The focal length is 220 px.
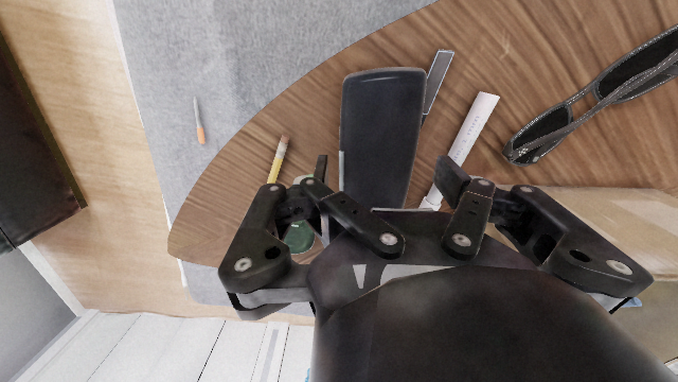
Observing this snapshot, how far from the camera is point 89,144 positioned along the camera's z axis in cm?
114.3

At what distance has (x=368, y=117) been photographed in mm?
148

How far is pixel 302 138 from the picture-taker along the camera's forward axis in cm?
19.3

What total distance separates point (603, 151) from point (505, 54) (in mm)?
143

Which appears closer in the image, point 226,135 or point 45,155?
point 226,135

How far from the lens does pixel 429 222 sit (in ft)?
0.305

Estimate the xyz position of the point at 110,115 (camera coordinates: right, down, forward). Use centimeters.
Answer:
(-113.2, -37.5, 106.7)

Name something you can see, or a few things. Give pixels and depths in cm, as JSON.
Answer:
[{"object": "yellow thin stick", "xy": [284, 142], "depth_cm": 18.9}, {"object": "white cylinder", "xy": [480, 116], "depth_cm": 16.8}, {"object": "folded sunglasses", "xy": [552, 128], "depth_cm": 18.5}]

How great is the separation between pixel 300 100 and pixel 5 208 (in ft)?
5.581

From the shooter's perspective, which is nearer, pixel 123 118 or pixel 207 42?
pixel 207 42

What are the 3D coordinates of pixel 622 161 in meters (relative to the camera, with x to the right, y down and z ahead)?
(0.269, -0.028, 0.204)

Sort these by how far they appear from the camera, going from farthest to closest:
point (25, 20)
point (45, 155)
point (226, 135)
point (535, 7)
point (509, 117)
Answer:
1. point (45, 155)
2. point (25, 20)
3. point (226, 135)
4. point (509, 117)
5. point (535, 7)

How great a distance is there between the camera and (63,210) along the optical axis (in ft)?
3.950

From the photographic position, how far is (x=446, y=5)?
14.4 centimetres

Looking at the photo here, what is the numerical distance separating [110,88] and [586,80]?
1566 millimetres

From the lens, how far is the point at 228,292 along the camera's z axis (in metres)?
0.075

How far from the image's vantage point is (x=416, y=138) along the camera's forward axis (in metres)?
0.163
